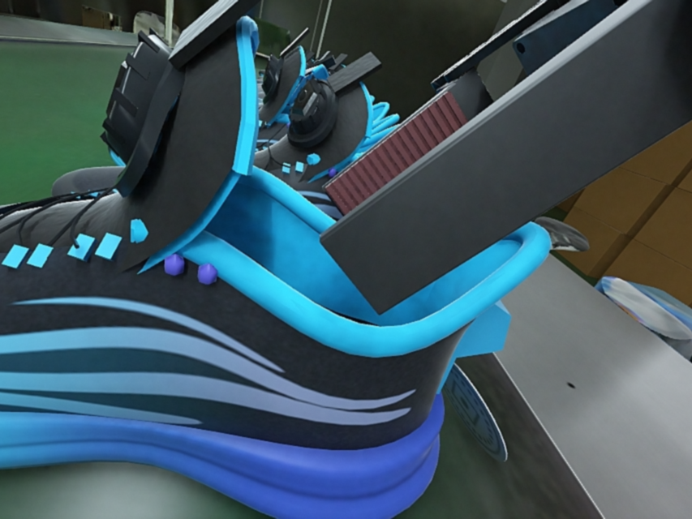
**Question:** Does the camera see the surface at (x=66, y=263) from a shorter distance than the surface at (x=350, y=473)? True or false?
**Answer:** True.

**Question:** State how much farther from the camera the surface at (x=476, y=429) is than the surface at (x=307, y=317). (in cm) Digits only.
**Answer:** 7.5

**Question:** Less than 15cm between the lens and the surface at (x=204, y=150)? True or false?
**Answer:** True.

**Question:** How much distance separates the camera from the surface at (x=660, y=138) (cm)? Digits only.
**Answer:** 6.6

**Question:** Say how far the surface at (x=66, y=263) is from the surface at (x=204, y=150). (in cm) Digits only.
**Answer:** 5.1

